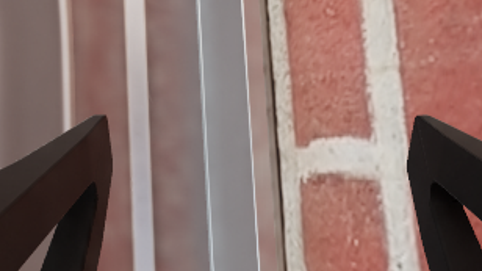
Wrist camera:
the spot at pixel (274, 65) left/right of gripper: right
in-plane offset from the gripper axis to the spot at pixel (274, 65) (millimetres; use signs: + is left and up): -20, -102
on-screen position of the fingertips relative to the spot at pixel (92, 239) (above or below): above
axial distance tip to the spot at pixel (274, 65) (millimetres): 207
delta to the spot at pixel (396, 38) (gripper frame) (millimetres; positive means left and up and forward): -72, -53, 148
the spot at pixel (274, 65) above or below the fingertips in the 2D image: above
